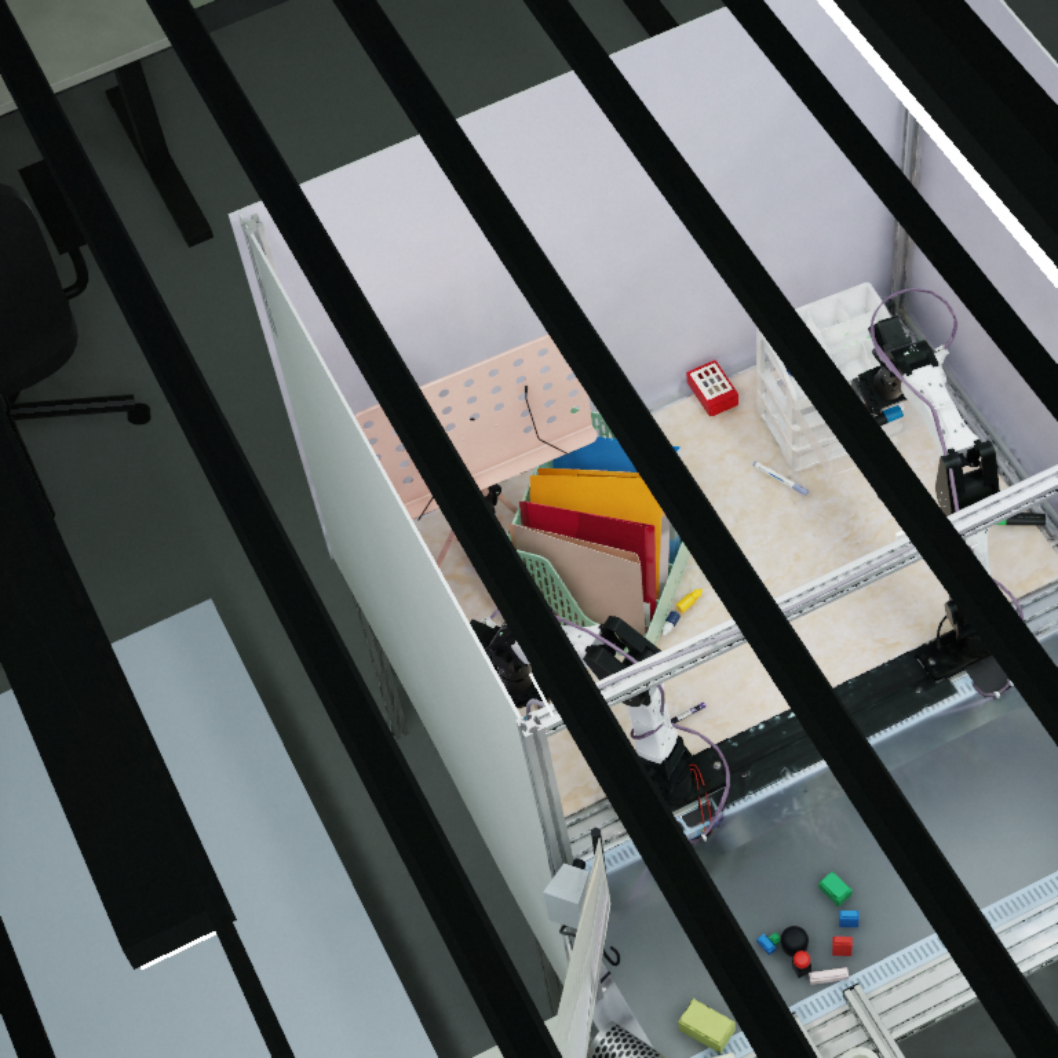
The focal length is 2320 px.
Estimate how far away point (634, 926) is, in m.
3.938
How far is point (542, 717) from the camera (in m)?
3.124
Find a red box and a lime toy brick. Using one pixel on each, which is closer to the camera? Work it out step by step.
Red box: pixel (712, 405), depth ≈ 449.0 cm
Lime toy brick: pixel (719, 1032), depth ≈ 377.7 cm
Comparison: 377.7 < 449.0
Closer: lime toy brick
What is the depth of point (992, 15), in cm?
382.9
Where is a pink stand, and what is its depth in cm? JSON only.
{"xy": [495, 447], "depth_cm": 391.8}
